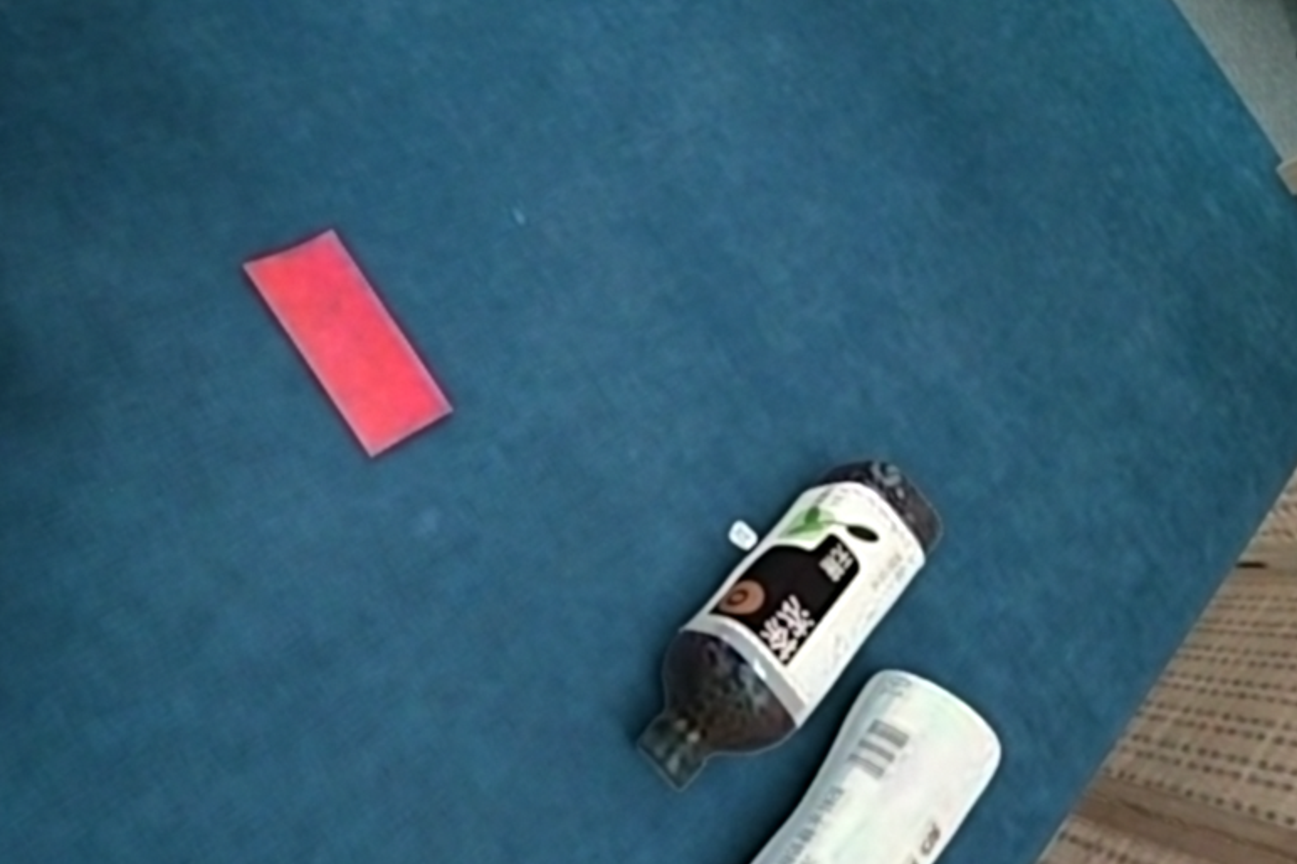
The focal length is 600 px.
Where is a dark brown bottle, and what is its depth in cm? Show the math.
Pixel: (802, 594)
Edge pixels: (687, 734), (915, 486)
Apparent size = √((915 − 687)² + (734 − 486)²) = 337 px
Physical size ≈ 17.1 cm
Distance = focal length × physical size / apparent size = 600 × 17.1 / 337 = 30.4 cm
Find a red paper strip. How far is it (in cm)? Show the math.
Pixel: (336, 313)
Edge pixels: (289, 250), (411, 433)
Apparent size = √((411 − 289)² + (433 − 250)²) = 220 px
Physical size ≈ 10.9 cm
Distance = focal length × physical size / apparent size = 600 × 10.9 / 220 = 29.7 cm
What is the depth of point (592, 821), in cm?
28.8
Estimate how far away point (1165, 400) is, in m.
0.484
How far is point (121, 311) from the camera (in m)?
0.274
